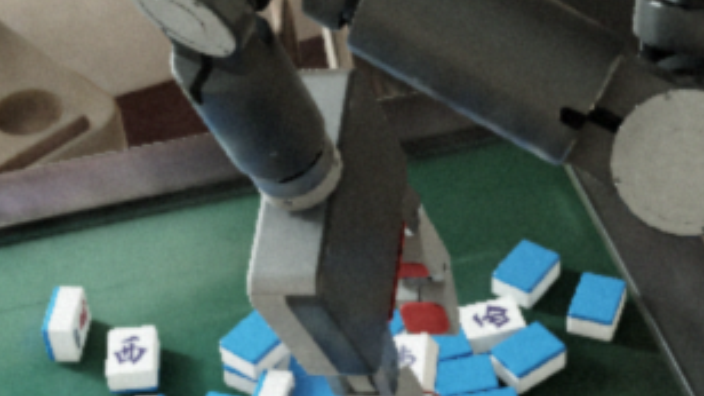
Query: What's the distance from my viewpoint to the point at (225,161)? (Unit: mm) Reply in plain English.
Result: The point at (225,161) is at a depth of 1368 mm.
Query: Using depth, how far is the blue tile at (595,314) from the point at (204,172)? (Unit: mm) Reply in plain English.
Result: A straight line from the blue tile at (595,314) to the point at (204,172) would be 358 mm long.
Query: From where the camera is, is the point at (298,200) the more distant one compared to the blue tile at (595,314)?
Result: Nope
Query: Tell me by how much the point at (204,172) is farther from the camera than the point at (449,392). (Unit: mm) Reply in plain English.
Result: The additional distance from the camera to the point at (204,172), beyond the point at (449,392), is 210 mm.
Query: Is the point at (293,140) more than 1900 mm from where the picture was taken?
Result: Nope
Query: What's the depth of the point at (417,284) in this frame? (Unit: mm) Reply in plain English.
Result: From the viewpoint of this photo, the point at (417,284) is 1074 mm away.
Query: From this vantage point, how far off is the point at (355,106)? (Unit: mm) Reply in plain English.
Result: The range from the camera to the point at (355,106) is 895 mm.
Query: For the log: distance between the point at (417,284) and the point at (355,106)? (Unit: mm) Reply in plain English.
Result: Between the point at (417,284) and the point at (355,106), the distance is 213 mm.
